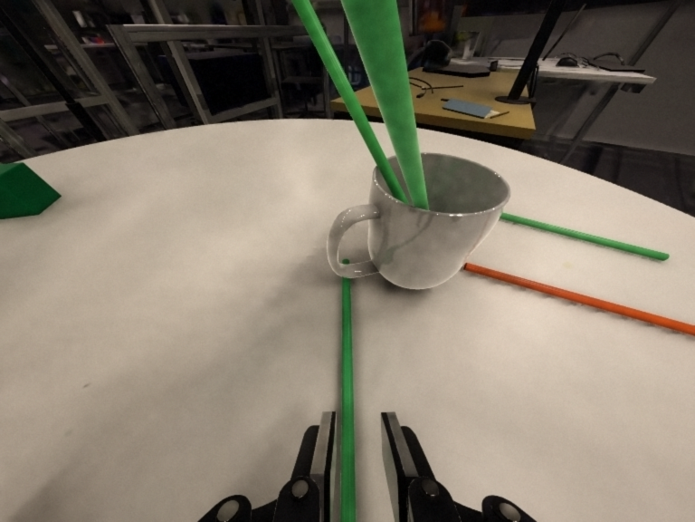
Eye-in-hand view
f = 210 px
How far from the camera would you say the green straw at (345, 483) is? about 11 cm
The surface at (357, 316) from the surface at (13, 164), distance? about 48 cm
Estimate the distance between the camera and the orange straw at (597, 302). about 18 cm
